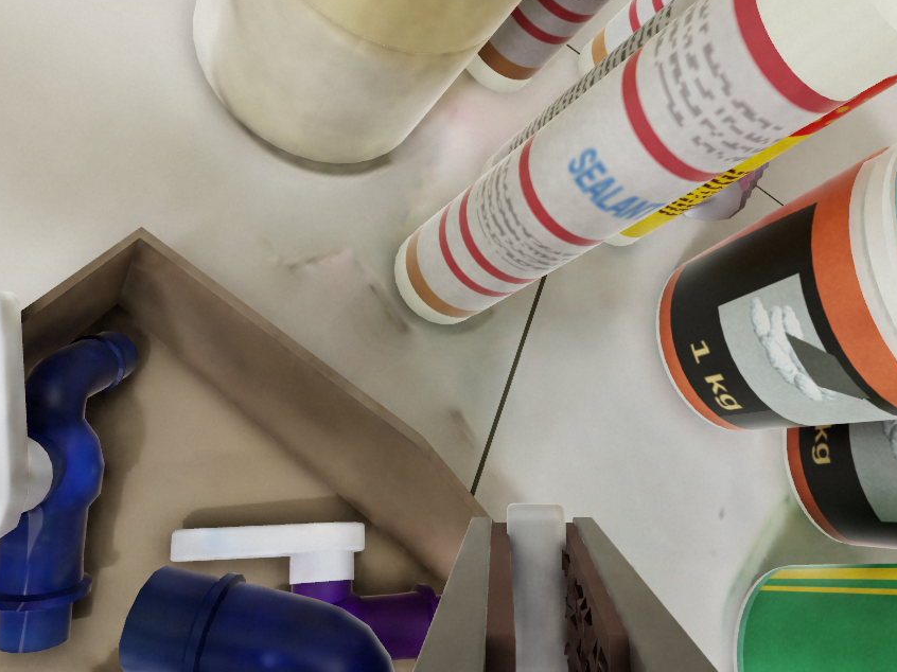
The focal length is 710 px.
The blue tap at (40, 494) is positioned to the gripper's left.
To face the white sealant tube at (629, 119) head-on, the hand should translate 2.7 cm right and 10.0 cm up.
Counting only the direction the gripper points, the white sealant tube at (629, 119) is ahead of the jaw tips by 5.3 cm.
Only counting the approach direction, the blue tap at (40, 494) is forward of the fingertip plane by 6.4 cm.
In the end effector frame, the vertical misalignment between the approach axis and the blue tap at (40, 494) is 0.3 cm up.
